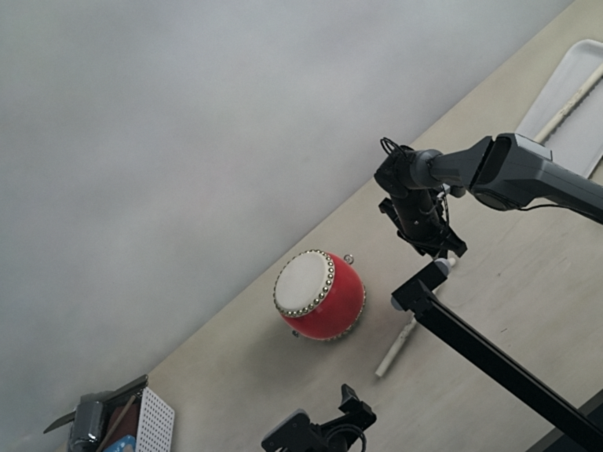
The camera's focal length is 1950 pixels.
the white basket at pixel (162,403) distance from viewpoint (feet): 11
